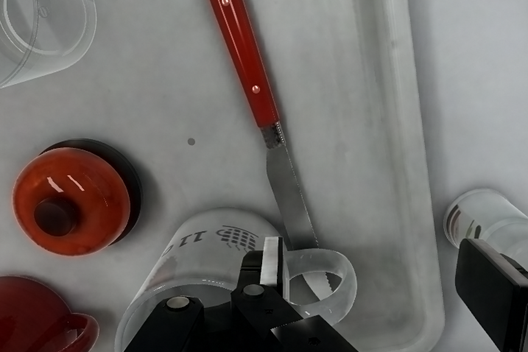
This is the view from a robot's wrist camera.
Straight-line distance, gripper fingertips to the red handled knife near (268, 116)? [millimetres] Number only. 124
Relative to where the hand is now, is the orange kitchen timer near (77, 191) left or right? left
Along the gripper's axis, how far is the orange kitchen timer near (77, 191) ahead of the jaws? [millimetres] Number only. 83
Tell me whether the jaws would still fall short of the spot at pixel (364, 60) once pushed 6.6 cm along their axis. Yes
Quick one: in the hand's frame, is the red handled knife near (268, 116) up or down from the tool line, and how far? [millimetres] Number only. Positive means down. -38
